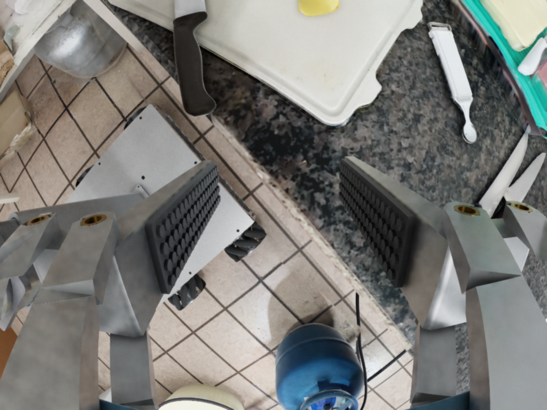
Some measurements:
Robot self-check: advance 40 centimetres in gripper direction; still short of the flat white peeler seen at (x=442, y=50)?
No

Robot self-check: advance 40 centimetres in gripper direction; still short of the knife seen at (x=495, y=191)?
No

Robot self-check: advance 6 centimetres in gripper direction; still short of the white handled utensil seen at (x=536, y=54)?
Yes

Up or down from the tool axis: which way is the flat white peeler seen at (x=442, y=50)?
Up

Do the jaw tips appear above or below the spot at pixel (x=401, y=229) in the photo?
Above

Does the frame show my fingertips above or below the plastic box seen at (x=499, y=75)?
Below

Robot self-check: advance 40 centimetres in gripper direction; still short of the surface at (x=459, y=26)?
No

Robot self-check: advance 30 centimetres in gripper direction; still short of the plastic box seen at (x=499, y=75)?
No

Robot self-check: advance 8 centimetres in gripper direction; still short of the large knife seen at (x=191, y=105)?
Yes

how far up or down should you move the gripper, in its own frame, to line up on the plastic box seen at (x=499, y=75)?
11.7 centimetres up

